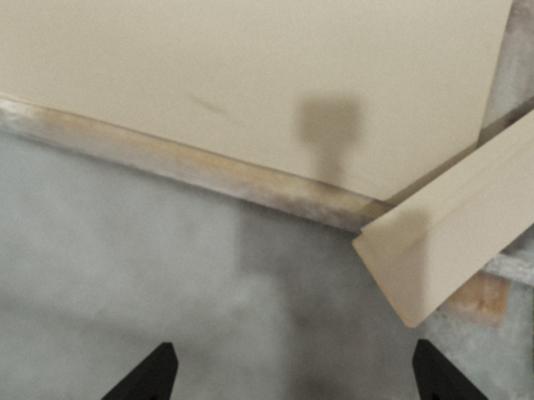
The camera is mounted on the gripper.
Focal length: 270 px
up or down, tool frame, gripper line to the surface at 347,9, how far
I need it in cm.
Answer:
13.1 centimeters up relative to the gripper axis.
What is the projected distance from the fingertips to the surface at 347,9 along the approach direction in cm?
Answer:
About 18.7 centimeters, forward only.
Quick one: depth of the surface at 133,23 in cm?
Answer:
About 20.1 centimeters.
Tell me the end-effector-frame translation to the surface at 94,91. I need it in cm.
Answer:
Head 14.9 centimeters left, 7.6 centimeters up and 14.8 centimeters forward.
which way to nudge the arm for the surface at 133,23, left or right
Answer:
That's left.
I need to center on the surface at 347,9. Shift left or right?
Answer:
The answer is right.
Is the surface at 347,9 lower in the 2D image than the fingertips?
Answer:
No.
